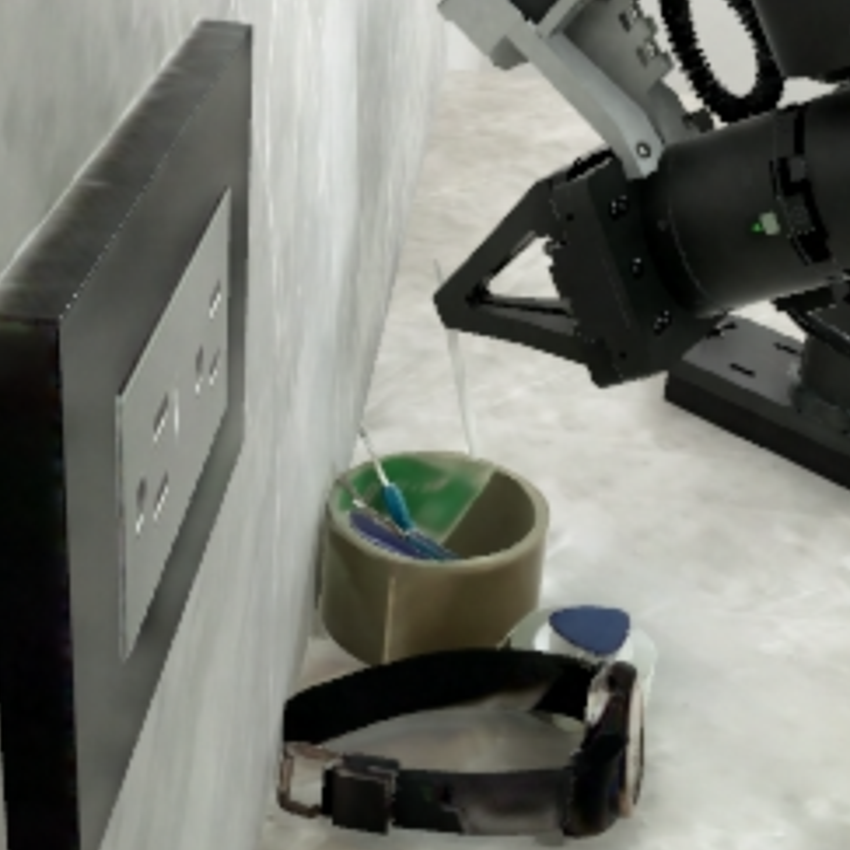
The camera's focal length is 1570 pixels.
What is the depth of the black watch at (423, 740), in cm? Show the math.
Physical span ≈ 12.0 cm
Edges: (283, 738), (643, 745)
Span in the image = √((643 − 283)² + (745 − 738)²) = 360 px
Depth = focal length × physical span ÷ span in the image = 1570 × 12.0 ÷ 360 = 52.3 cm
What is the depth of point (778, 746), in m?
0.550
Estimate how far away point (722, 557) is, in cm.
65.8
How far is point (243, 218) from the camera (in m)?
0.272
